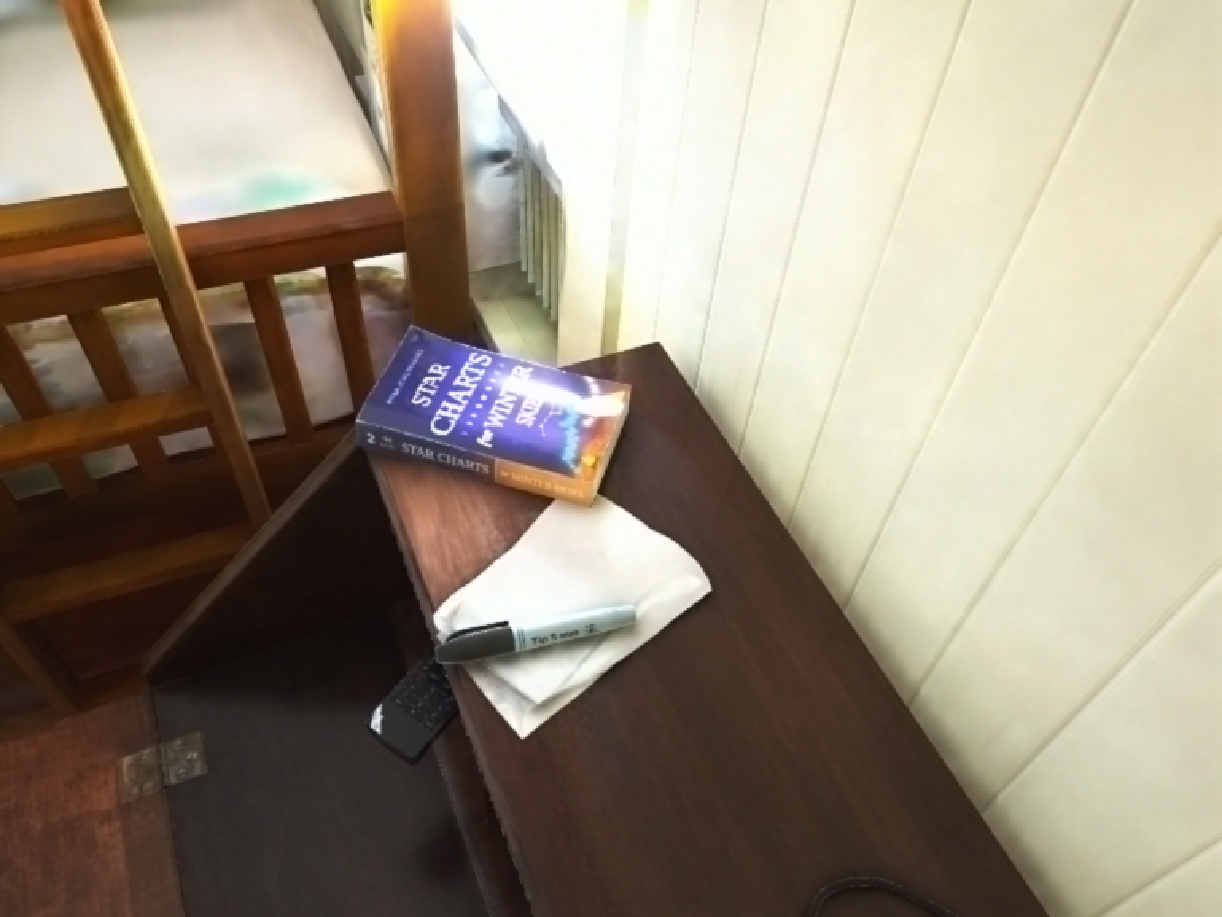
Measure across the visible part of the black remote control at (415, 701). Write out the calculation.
Physical size ≈ 5.1 cm
Endpoints: (397, 684), (444, 729)
Apparent size = √((444 − 397)² + (729 − 684)²) = 65 px
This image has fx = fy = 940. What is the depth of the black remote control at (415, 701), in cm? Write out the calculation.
Depth = focal length × physical size ÷ apparent size = 940 × 5.1 ÷ 65 = 73.8 cm
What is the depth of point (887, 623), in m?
0.668
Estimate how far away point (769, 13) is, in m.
0.598
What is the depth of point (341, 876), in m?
0.777
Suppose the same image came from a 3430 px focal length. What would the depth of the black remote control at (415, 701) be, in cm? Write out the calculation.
Depth = focal length × physical size ÷ apparent size = 3430 × 5.1 ÷ 65 = 269.1 cm
